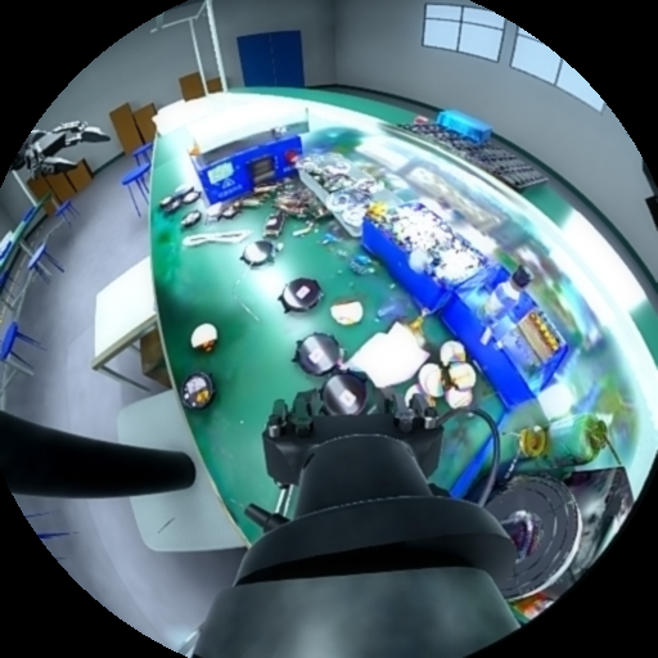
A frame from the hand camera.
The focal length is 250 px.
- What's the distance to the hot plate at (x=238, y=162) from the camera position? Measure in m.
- Close to 0.355 m.
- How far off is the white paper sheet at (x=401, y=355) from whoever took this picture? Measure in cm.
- Close to 25.2 cm.
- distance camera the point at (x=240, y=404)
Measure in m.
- Somewhere near 0.236 m.
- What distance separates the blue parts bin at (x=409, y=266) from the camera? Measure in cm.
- About 26.4 cm.
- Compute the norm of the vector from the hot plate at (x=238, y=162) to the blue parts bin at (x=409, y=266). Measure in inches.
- About 14.0 in, straight-line.
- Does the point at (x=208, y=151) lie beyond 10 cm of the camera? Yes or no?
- yes
